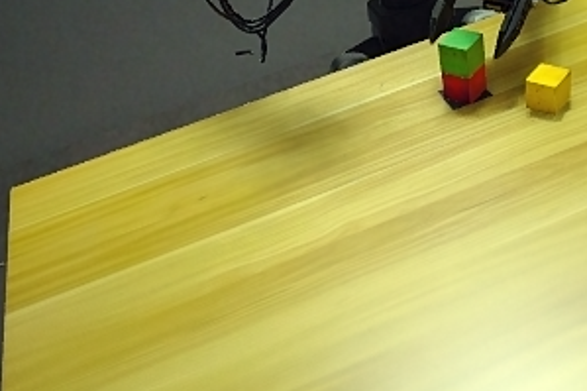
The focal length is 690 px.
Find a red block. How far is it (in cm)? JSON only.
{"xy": [454, 89], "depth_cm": 84.9}
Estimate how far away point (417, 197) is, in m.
0.749
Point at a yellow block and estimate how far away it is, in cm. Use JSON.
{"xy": [556, 87], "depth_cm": 78.1}
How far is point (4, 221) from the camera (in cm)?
215.1
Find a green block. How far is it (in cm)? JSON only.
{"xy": [466, 54], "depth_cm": 79.6}
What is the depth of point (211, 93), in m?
2.475
